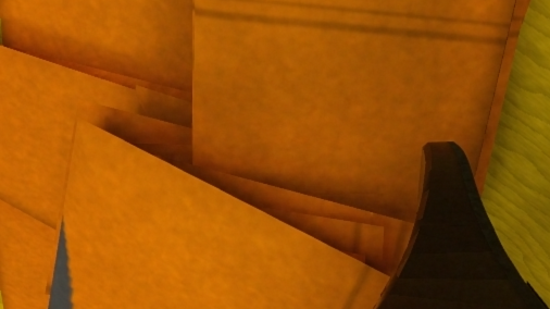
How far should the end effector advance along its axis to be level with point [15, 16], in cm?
Roughly 8.5 centimeters ahead of the tips.
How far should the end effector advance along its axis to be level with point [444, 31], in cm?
Roughly 4.2 centimeters ahead of the tips.
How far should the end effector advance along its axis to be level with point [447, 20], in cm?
Roughly 4.3 centimeters ahead of the tips.
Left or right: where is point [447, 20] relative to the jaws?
Easy: left.
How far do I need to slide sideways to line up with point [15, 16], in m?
About 0.139 meters to the left.
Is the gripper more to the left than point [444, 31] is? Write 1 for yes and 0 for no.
0
